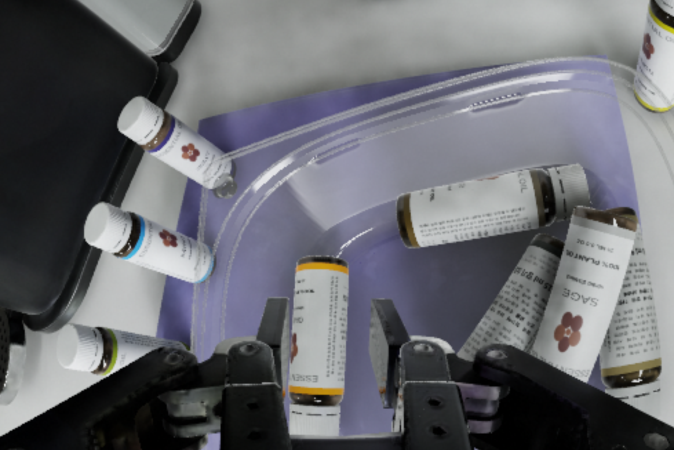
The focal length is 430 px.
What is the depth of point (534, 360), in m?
0.093
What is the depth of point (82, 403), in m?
0.075
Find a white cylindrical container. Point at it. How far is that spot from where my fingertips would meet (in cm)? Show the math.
Where the fingertips would meet: at (329, 323), depth: about 15.0 cm
White cylindrical container: at (312, 325), depth: about 17.2 cm
Forward = object depth - fingertip depth = 17.2 - 15.0 = 2.2 cm
Right of the fingertips: about -0.6 cm
Down from the fingertips: about 0.6 cm
Straight-line distance = sqrt(forward^2 + right^2 + down^2) = sqrt(2.2^2 + (-0.6)^2 + 0.6^2) = 2.4 cm
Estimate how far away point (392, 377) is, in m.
0.113
